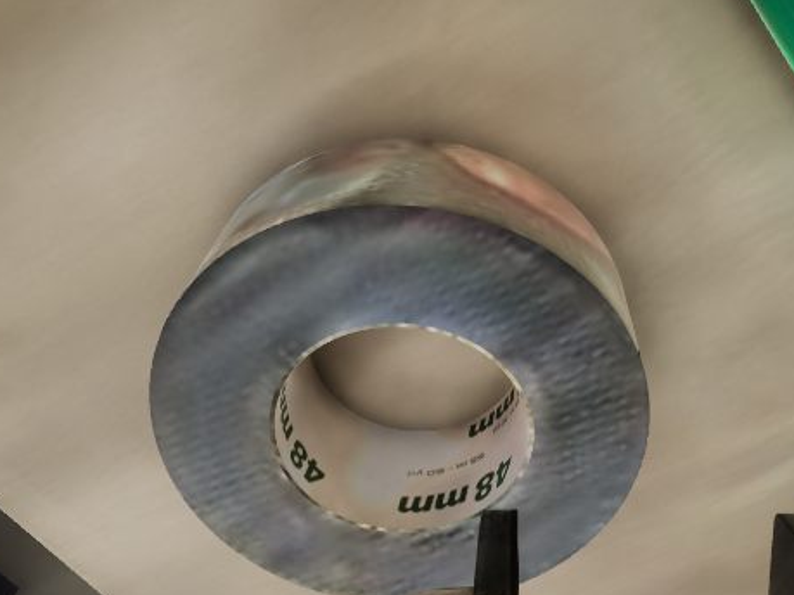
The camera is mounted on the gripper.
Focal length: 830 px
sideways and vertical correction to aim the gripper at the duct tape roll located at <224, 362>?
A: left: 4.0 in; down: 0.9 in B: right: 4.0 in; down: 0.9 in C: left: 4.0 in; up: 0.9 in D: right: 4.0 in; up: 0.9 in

C

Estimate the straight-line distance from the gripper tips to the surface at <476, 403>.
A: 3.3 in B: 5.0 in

B

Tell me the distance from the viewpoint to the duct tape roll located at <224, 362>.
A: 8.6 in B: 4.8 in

A

